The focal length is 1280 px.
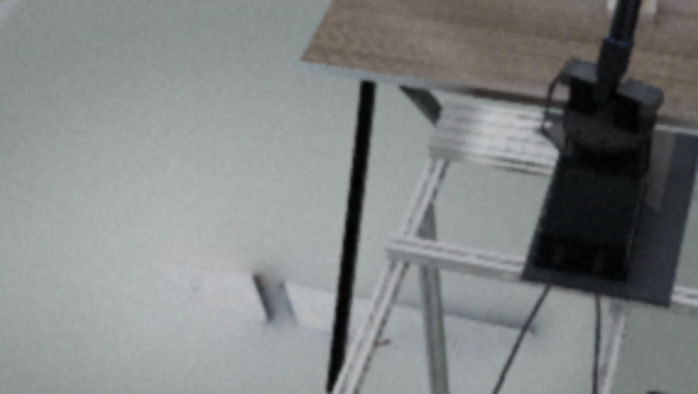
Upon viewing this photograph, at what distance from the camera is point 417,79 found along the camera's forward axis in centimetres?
154.3

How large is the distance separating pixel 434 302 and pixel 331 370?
49.8 cm

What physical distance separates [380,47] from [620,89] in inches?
15.42

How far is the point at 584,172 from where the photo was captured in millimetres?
1324

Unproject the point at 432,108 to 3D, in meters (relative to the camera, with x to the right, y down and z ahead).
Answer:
(0.144, -0.152, 2.190)

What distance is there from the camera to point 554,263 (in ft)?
4.15

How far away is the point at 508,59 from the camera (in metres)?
1.55

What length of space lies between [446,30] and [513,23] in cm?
8.4

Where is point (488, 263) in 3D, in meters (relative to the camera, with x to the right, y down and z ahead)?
(0.145, 0.068, 1.325)

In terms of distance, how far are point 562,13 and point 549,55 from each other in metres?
0.08

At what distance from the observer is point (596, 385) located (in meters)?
1.19

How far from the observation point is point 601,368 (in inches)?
49.03

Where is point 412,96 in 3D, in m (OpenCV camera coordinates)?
(0.105, -0.165, 2.087)

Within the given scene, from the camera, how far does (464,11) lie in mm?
1624

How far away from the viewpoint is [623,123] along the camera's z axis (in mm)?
1307

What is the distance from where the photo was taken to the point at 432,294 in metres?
1.54
